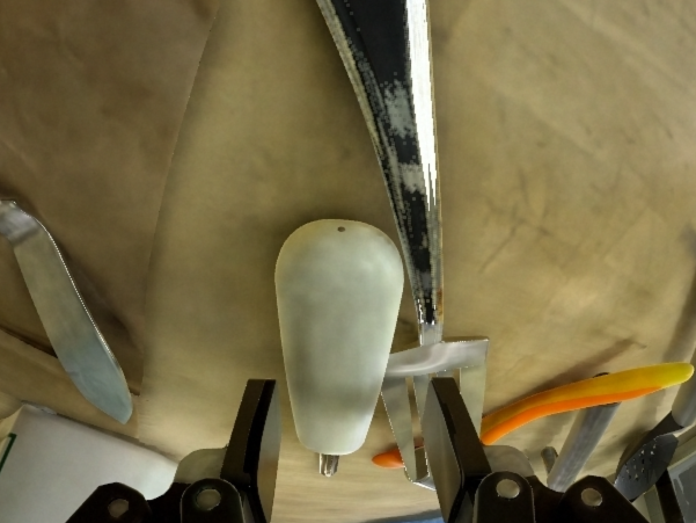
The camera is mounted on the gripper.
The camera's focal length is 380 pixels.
Measured from the camera, the farther of the fork at (363, 13) and the surface at (192, 401) is the surface at (192, 401).
From the viewpoint of this photo, the surface at (207, 491) is 6.1 cm away.
Going straight from the steel spreader at (97, 384) to the fork at (363, 13) covers 11.7 cm.
The distance between the lens and the steel spreader at (97, 384) is 9.5 cm.
Comparing the white handled utensil at (336, 292) with the surface at (563, 368), the nearer to the camera is the white handled utensil at (336, 292).
